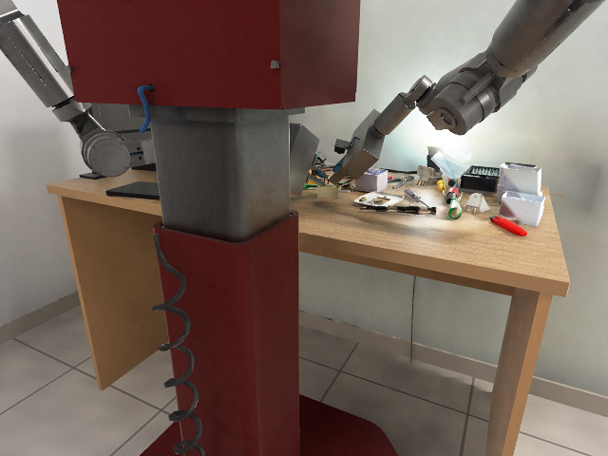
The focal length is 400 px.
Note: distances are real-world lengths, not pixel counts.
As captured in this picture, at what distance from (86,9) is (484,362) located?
60.40 inches

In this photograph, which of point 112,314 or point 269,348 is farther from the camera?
point 112,314

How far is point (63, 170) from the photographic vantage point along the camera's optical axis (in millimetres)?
1768

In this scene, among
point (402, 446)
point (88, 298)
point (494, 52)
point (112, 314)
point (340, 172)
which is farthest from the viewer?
point (112, 314)

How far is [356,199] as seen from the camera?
986 millimetres

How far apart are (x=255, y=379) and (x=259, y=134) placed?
0.960 feet

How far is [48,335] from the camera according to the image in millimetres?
1700

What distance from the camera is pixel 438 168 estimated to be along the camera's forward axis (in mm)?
1167

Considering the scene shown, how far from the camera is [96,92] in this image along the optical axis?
16.51 inches

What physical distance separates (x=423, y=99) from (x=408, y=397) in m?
1.043

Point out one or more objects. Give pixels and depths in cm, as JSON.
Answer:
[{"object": "red utility knife", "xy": [504, 224], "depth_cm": 80.3}, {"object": "flat black slab", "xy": [144, 187], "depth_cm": 106.4}, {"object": "white box", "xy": [520, 180], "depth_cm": 87.2}]

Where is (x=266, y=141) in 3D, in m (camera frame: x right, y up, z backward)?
(-0.042, 0.096, -0.443)

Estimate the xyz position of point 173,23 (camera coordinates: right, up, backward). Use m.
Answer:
(-0.114, 0.179, -0.349)

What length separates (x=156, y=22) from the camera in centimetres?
35.7

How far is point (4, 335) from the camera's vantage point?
1648 millimetres

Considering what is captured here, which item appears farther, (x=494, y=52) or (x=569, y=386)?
(x=569, y=386)

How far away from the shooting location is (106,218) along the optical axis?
4.278 ft

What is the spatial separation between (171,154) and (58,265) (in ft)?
5.609
